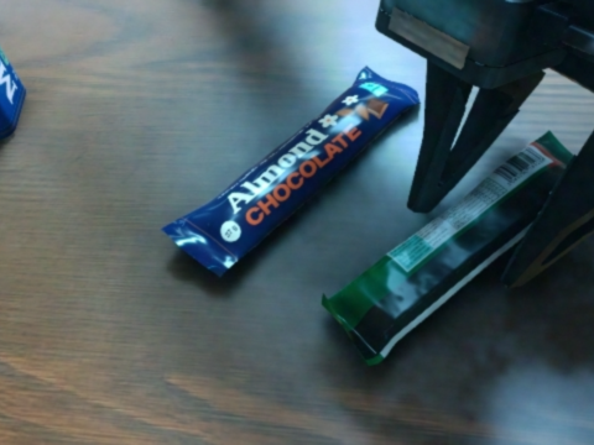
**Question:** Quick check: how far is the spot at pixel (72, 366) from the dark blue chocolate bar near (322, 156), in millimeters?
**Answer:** 139 millimetres

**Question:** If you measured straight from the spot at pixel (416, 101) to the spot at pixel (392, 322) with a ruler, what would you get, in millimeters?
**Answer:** 122 millimetres

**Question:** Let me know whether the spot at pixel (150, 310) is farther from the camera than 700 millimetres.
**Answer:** No

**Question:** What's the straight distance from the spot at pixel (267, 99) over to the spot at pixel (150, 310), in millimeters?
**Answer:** 132 millimetres

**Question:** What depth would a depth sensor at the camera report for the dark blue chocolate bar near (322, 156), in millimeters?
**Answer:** 291 millimetres

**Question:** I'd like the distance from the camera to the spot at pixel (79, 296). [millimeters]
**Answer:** 279 millimetres

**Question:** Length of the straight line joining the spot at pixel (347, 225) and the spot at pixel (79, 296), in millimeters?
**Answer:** 121 millimetres

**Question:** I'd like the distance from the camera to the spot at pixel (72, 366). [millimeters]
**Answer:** 259 millimetres

